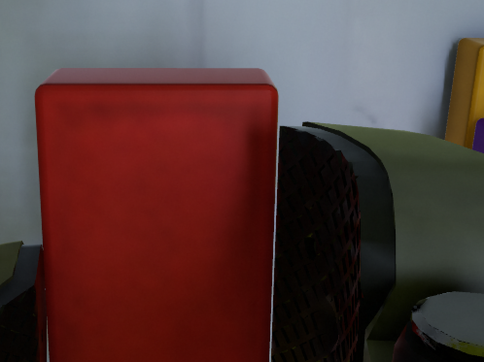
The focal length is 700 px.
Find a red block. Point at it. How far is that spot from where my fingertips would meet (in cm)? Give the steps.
Where the fingertips would meet: pixel (160, 282), depth ≈ 9.9 cm
Red block: pixel (168, 221), depth ≈ 8.7 cm
Forward = object depth - fingertip depth = 8.7 - 9.9 = -1.2 cm
Right of the fingertips ≈ 0.1 cm
Down from the fingertips ≈ -1.0 cm
Distance = sqrt(forward^2 + right^2 + down^2) = sqrt((-1.2)^2 + 0.1^2 + (-1.0)^2) = 1.6 cm
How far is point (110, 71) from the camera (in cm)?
9.2
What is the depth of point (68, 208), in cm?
8.7
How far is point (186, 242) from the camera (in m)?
0.088
